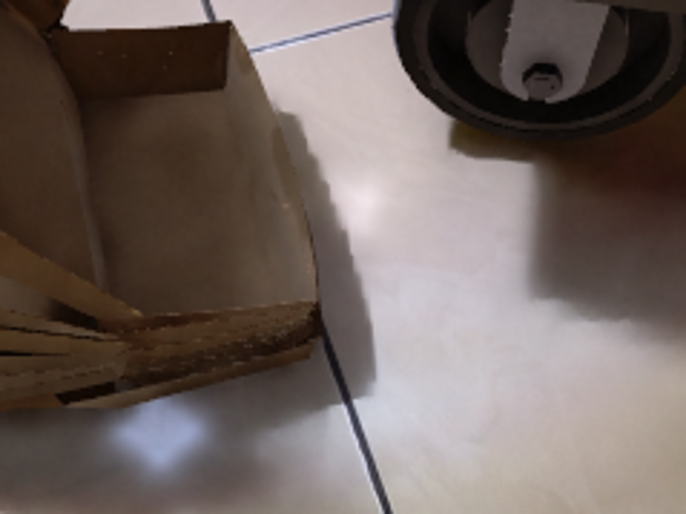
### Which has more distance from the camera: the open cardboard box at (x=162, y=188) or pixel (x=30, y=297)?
The open cardboard box at (x=162, y=188)

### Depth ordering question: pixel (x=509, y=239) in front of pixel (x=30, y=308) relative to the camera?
No

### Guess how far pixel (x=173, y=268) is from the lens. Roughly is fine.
Approximately 44 centimeters

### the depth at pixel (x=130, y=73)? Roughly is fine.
Approximately 49 centimeters

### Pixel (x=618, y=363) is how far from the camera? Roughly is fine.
Approximately 45 centimeters

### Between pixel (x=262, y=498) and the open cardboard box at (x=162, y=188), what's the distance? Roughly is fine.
Approximately 18 centimeters

